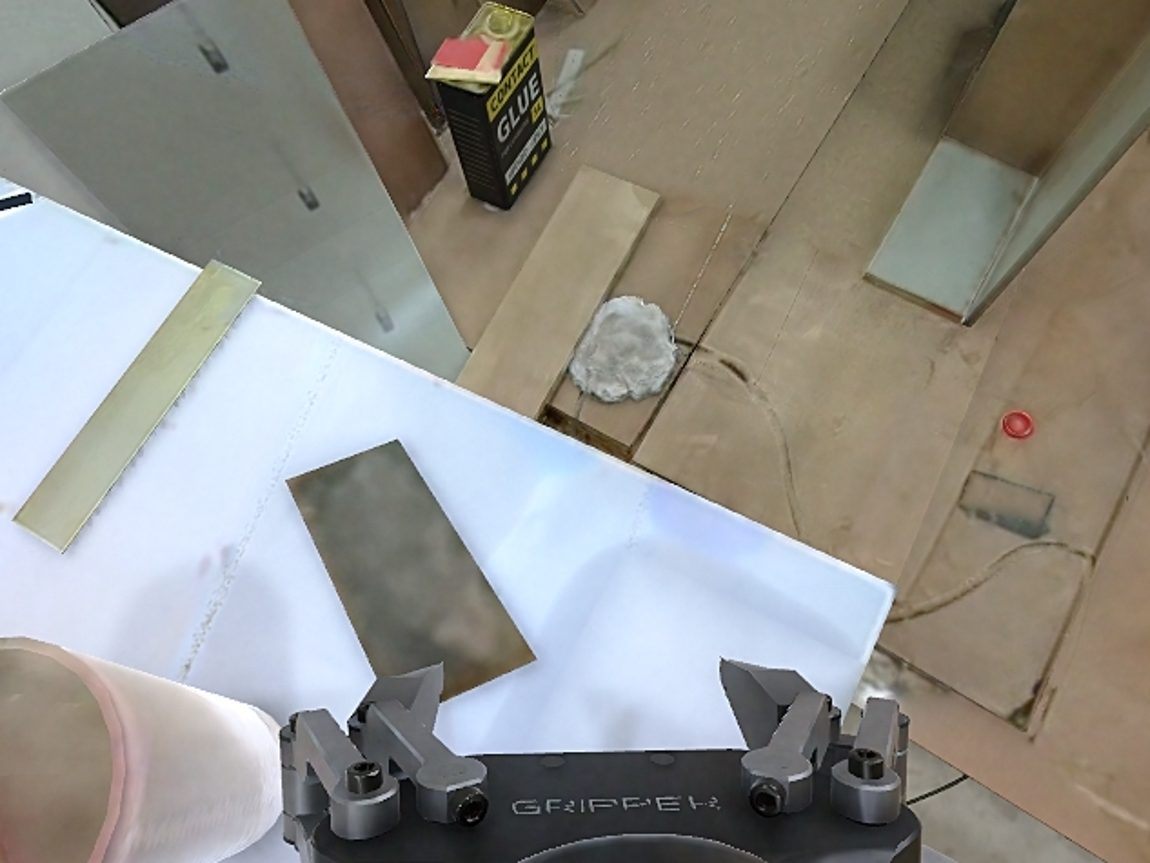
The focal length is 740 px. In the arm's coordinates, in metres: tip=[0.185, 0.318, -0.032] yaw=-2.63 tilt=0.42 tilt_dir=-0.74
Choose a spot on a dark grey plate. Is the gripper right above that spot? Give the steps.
Dark grey plate: pixel (402, 629)
Where the gripper would land: (594, 674)
Offset right in the image ≈ -0.076 m
Offset up in the image ≈ 0.020 m
Image right, in the arm's axes = (cos(yaw), sin(yaw)) = (cos(-2.63), sin(-2.63)) = (-0.872, -0.490)
Image up, in the arm's axes = (-sin(yaw), cos(yaw)) = (0.490, -0.872)
Move = offset right * image right + offset up * image up = -0.076 * (-0.872, -0.490) + 0.020 * (0.490, -0.872) = (0.076, 0.020) m
Target = tip + move = (0.185, 0.318) + (0.076, 0.020) = (0.261, 0.338) m
Length of the move = sqrt(0.076^2 + 0.020^2) = 0.079 m
Lined up (within 0.02 m)? 0.079 >= 0.02, so no
